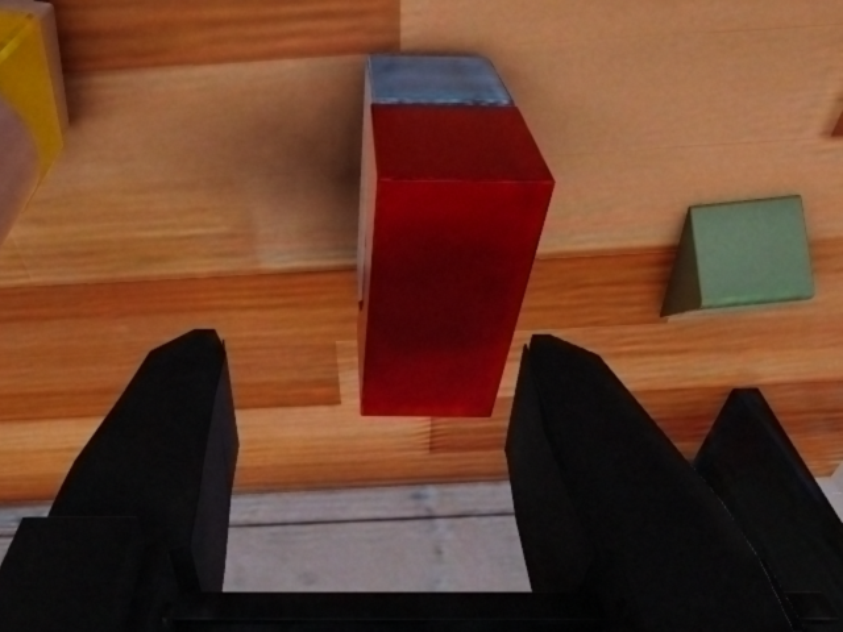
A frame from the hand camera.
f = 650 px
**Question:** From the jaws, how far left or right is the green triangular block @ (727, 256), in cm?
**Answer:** right 10.0 cm

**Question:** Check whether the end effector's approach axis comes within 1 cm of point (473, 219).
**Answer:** no

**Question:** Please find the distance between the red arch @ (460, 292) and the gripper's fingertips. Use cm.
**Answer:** about 2.7 cm

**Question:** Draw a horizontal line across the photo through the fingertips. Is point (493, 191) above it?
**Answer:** yes

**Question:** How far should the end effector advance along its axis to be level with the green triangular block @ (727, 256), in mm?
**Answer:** about 71 mm

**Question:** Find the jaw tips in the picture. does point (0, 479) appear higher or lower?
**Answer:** lower

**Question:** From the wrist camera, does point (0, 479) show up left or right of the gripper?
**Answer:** left

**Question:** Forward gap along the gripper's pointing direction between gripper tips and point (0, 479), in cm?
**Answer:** about 8.3 cm

